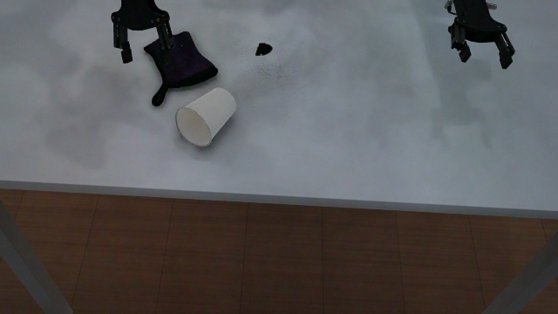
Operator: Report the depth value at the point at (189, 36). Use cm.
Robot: 106.3 centimetres
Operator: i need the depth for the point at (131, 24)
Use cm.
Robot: 86.8 centimetres
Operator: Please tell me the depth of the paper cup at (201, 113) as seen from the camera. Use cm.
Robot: 88.8 centimetres
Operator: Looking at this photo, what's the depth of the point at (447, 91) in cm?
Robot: 103.4 centimetres
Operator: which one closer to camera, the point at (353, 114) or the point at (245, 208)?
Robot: the point at (353, 114)
